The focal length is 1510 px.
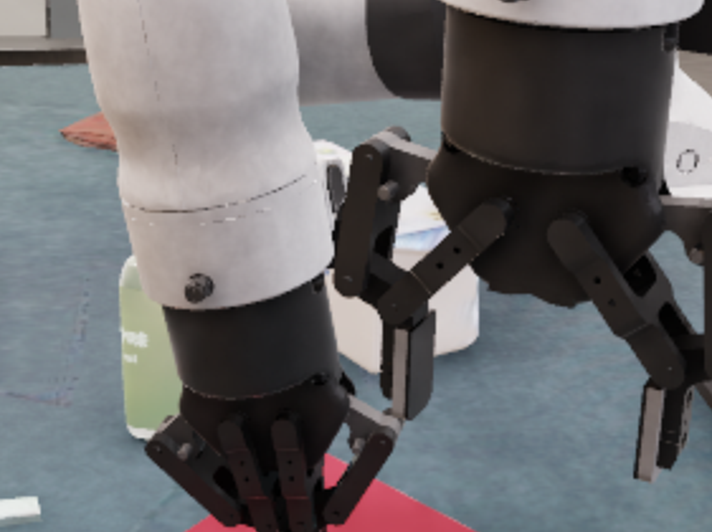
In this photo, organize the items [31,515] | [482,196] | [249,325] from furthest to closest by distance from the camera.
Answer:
1. [31,515]
2. [249,325]
3. [482,196]

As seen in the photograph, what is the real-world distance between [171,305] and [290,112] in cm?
9.8

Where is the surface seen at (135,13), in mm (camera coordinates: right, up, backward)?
(-88, 100, -607)

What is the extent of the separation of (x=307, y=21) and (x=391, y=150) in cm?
17.4

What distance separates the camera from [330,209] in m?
0.696

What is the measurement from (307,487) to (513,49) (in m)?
0.321

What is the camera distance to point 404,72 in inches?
26.77

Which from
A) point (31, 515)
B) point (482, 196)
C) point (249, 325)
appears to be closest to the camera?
point (482, 196)

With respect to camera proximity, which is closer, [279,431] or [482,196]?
[482,196]

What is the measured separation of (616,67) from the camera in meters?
0.453

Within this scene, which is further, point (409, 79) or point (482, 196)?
point (409, 79)

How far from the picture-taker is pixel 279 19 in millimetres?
633

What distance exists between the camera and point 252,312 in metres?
0.661

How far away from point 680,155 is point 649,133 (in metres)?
0.936

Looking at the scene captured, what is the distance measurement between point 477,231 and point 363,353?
571 mm

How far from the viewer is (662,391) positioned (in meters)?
0.501

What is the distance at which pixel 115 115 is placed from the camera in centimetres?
63.5

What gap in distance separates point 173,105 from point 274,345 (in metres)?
0.119

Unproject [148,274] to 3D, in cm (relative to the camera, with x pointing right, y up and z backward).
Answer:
(-9.0, -0.4, -66.6)

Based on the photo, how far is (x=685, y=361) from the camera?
19.52 inches

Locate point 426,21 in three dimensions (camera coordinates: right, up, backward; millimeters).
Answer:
(31, 107, -659)

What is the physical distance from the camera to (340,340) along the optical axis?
1.088m

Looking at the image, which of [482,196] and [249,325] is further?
[249,325]
